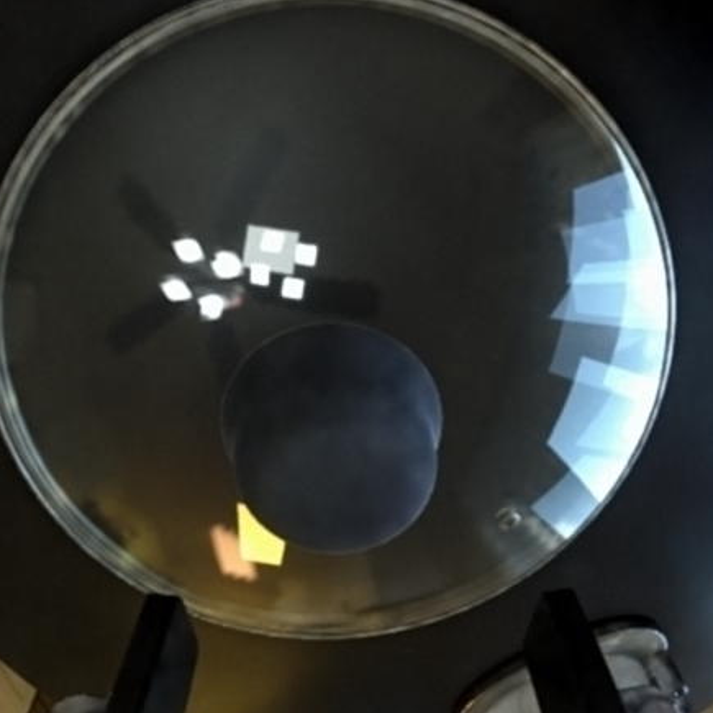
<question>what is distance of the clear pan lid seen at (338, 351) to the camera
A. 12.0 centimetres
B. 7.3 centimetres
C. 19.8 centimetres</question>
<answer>A. 12.0 centimetres</answer>
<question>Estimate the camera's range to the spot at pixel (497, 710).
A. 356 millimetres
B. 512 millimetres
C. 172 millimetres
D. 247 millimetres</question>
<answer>D. 247 millimetres</answer>
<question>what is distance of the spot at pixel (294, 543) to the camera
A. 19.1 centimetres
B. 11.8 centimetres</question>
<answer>B. 11.8 centimetres</answer>
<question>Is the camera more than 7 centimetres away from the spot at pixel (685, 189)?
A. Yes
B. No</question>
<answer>A. Yes</answer>
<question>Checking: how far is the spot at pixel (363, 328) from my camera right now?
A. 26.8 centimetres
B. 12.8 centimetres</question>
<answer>B. 12.8 centimetres</answer>
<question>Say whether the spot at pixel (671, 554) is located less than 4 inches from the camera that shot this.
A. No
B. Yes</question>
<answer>A. No</answer>
